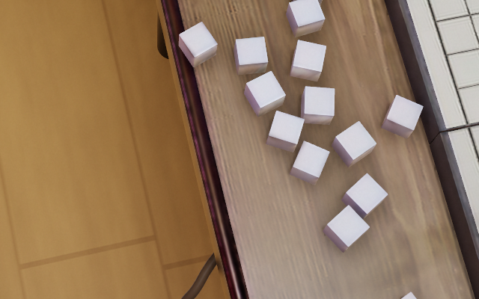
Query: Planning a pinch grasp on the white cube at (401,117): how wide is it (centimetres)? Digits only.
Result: 1.2
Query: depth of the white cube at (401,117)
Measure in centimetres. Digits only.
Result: 38.8
